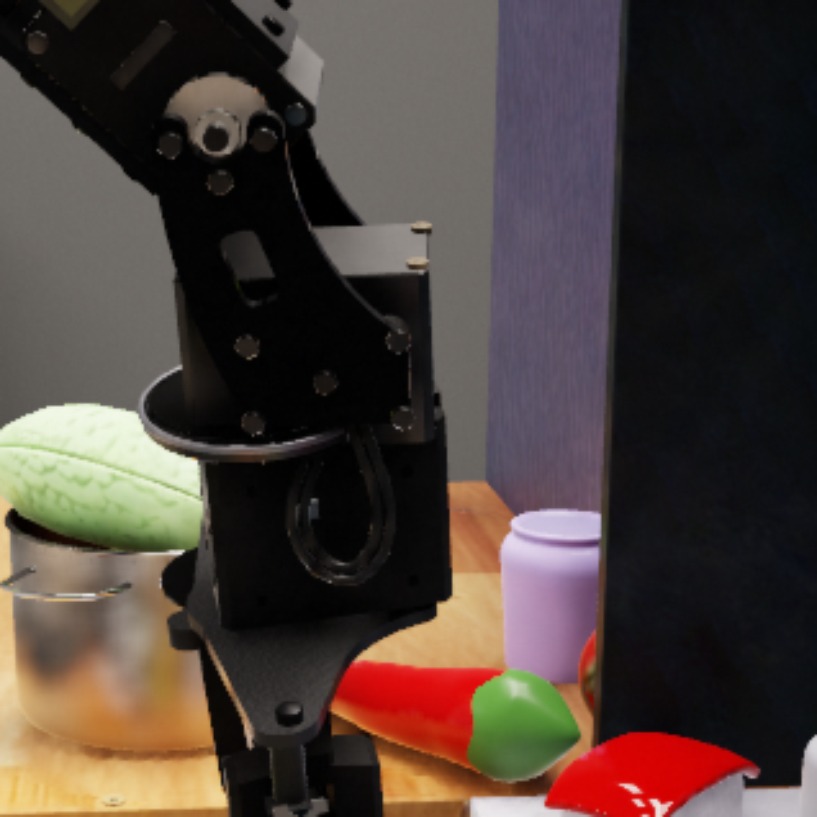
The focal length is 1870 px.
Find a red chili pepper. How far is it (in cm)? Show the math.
Pixel: (468, 702)
Edge pixels: (441, 757), (475, 668)
Apparent size = √((475 - 441)² + (757 - 668)²) = 95 px
Physical size ≈ 2.9 cm
Distance = focal length · physical size / apparent size = 1870 · 2.9 / 95 = 57.1 cm
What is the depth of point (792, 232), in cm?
53.3
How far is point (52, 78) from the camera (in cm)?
32.2
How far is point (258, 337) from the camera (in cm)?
33.4
